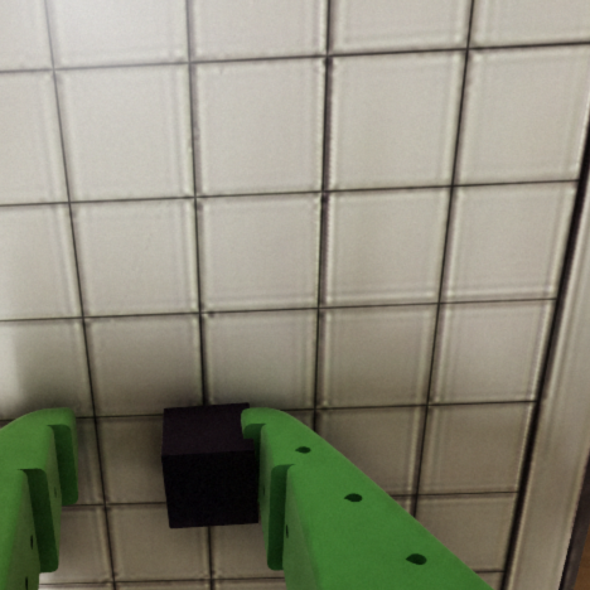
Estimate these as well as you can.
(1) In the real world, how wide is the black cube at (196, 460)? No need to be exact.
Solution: Close to 1 cm.
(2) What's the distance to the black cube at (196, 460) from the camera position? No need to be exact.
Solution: It's about 9 cm away.
